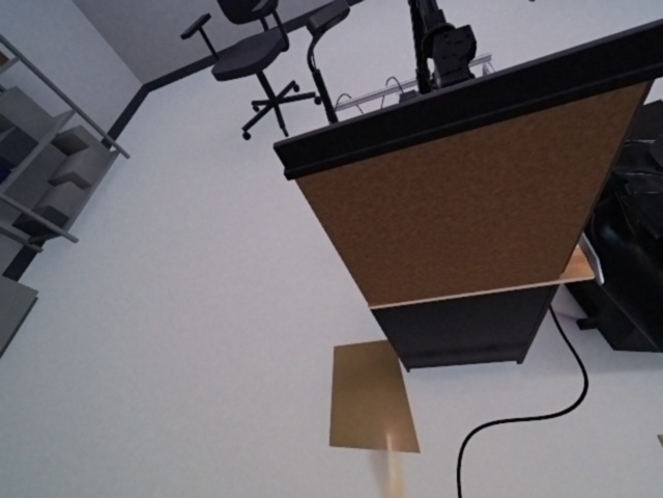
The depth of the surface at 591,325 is 0.91 m.
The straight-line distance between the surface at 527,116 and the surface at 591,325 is 0.91 m.
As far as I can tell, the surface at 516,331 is 0.73 m from the camera.
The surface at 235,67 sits 1.88 m from the camera.
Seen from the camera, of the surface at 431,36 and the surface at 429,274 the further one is the surface at 429,274.
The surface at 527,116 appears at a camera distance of 0.29 m.
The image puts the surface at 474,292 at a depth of 0.57 m.
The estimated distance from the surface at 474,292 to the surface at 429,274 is 0.11 m.
